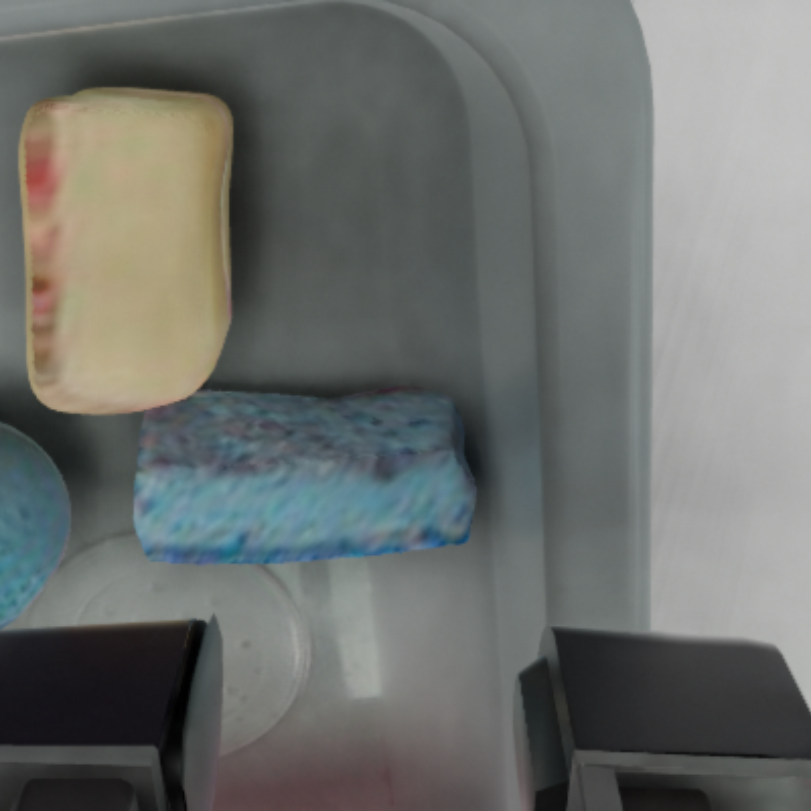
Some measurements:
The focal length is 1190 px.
how long is the blue sponge located at (412, 491) actually, not in the image
Use cm. Answer in JSON.

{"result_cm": 6.3}

The yellow sponge located at (167, 305) — real length in cm? Answer in JSON.

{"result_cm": 5.4}

I need the width of the yellow sponge located at (167, 305). Use cm. Answer in JSON.

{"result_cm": 3.6}

Planning a pinch grasp: is the blue sponge located at (412, 491) narrower than the 1 centimeter finger gap? Answer in JSON.

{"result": false}

